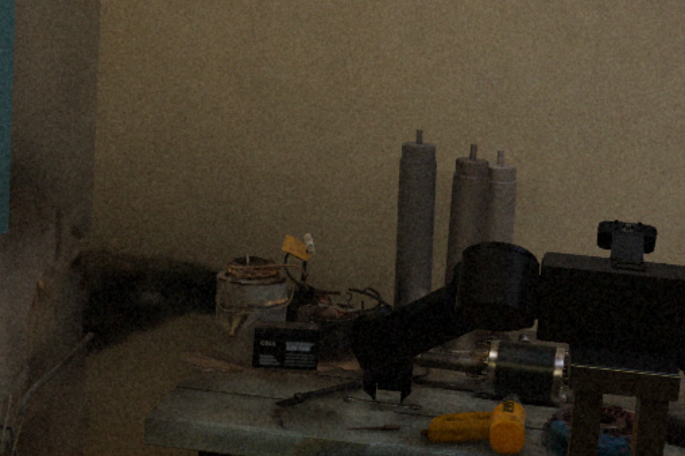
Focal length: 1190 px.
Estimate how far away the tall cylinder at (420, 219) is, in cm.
286.2
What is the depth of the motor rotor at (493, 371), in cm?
267.2
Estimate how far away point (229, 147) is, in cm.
338.9
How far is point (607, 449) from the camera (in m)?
2.297
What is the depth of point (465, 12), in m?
3.266
